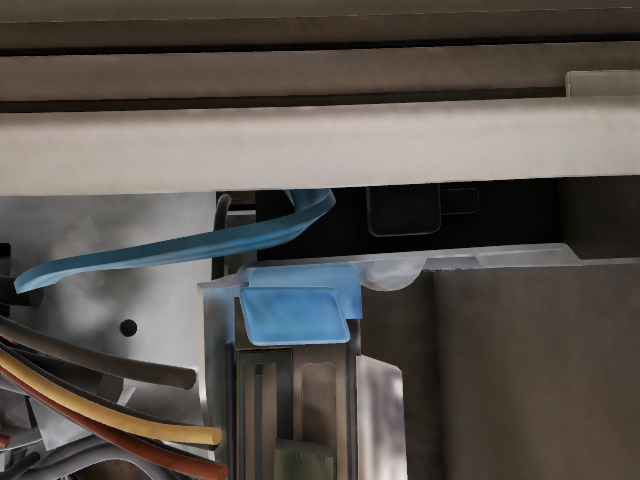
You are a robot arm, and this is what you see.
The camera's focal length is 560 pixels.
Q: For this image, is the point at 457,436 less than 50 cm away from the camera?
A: Yes
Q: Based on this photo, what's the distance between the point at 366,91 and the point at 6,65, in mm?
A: 47 mm
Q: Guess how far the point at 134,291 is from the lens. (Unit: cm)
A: 14 cm
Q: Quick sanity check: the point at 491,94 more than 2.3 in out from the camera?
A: Yes
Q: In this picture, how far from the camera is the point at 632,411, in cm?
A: 9 cm
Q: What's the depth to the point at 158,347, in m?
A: 0.14 m
